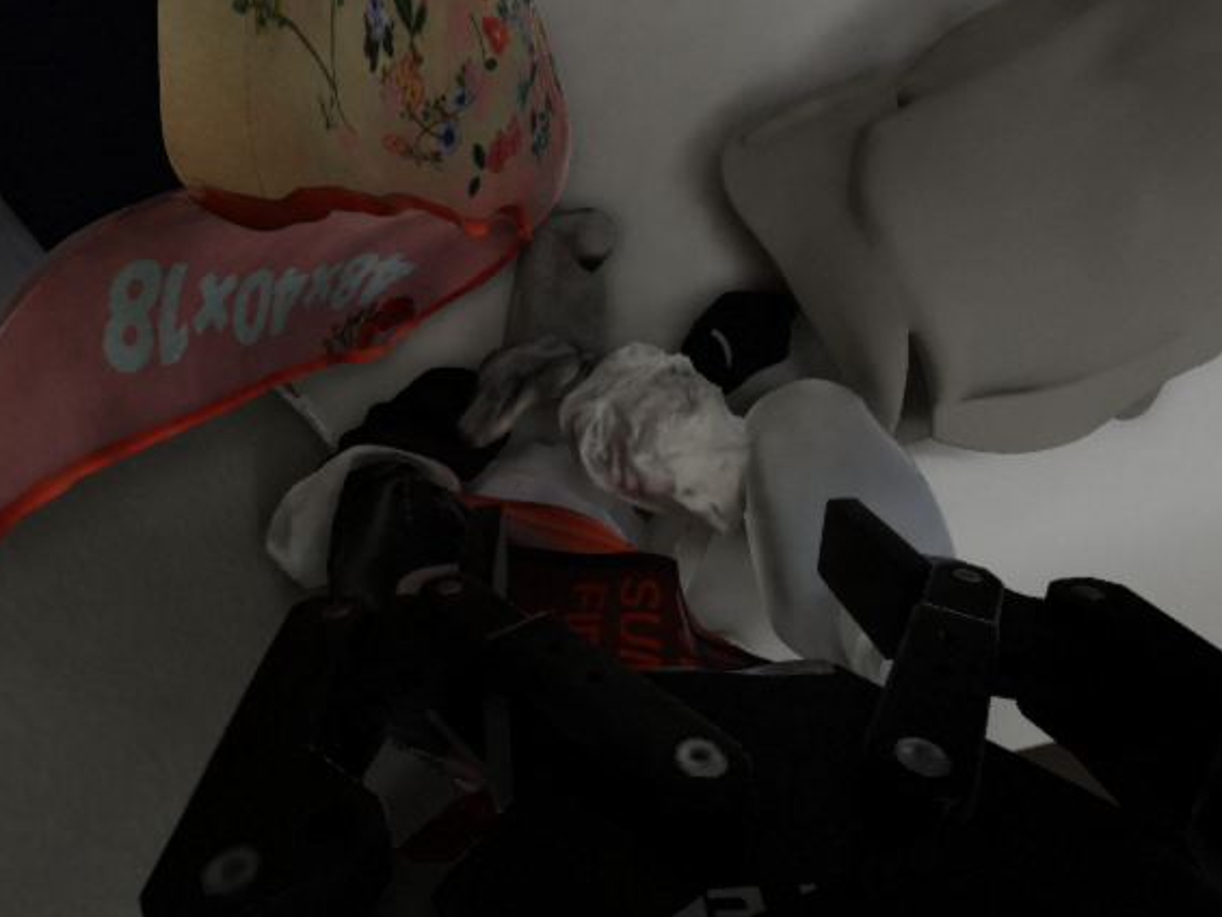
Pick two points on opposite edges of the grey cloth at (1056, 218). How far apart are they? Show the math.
Physical span ≈ 28.3 cm
Opposite edges: (951, 28), (1155, 397)
Span in pixels = sqrt((1155 - 951)^2 + (397 - 28)^2) = 422 px
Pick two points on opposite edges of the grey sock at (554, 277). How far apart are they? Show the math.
Physical span ≈ 7.4 cm
Opposite edges: (514, 271), (605, 286)
Span in pixels = sqrt((605 - 514)^2 + (286 - 271)^2) = 92 px
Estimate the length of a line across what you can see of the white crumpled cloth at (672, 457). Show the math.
Physical span ≈ 15.3 cm
Opposite edges: (597, 365), (732, 529)
Span in pixels = sqrt((732 - 597)^2 + (529 - 365)^2) = 212 px
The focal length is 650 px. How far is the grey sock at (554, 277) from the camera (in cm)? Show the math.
Depth = focal length * physical span / span in pixels = 650 * 7.4 / 92 = 52.3 cm
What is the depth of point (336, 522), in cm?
45.4
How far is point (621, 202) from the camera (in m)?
0.51
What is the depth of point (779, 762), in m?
0.08
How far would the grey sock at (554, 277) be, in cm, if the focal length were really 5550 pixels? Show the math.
Depth = focal length * physical span / span in pixels = 5550 * 7.4 / 92 = 446.4 cm
